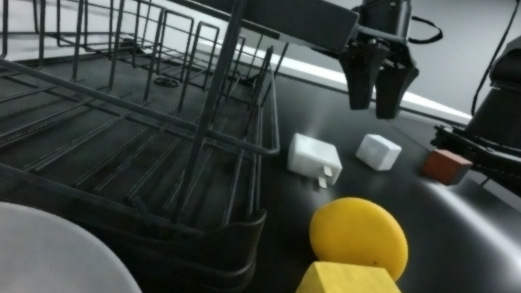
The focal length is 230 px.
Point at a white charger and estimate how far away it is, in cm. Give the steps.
Position in the image: (309, 151)
Edges: (289, 151), (340, 171)
Size in the image = √((340 - 289)² + (171 - 151)²) = 55 px
True size ≈ 4.9 cm
Depth = focal length × true size / size in the image = 230 × 4.9 / 55 = 20.5 cm
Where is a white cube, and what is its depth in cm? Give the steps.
Position in the image: (383, 160)
Edges: (370, 166), (385, 138)
Size in the image = √((385 - 370)² + (166 - 138)²) = 32 px
True size ≈ 4.0 cm
Depth = focal length × true size / size in the image = 230 × 4.0 / 32 = 28.8 cm
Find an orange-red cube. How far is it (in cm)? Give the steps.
Position in the image: (439, 163)
Edges: (438, 181), (454, 154)
Size in the image = √((454 - 438)² + (181 - 154)²) = 31 px
True size ≈ 4.3 cm
Depth = focal length × true size / size in the image = 230 × 4.3 / 31 = 31.9 cm
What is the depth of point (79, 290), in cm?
8.6
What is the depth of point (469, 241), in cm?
19.5
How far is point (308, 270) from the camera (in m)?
0.094
